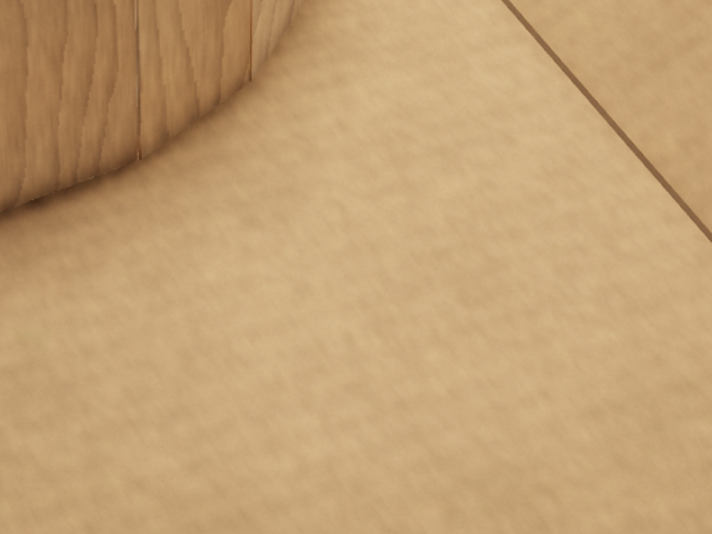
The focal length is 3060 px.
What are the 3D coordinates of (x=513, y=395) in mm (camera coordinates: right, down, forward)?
(19, 16, 377)

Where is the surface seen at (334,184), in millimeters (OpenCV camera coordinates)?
(-3, -11, 409)

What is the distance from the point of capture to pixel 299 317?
15.26 inches

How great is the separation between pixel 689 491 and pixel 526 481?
1.9 centimetres

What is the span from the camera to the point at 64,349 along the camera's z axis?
1.252ft

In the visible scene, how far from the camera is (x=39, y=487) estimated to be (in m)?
0.36

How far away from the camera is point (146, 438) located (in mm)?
369

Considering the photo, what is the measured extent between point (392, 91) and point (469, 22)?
0.80 inches

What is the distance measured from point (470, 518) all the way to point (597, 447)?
2.0 cm

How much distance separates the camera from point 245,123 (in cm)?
41.9

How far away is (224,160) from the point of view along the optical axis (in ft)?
1.35

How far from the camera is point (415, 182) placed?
0.41 m

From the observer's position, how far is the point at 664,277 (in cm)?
39.6

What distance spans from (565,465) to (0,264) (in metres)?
0.08

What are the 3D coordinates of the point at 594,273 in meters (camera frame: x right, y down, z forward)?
(0.031, 0.001, 0.396)

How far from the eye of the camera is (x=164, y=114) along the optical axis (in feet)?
1.35
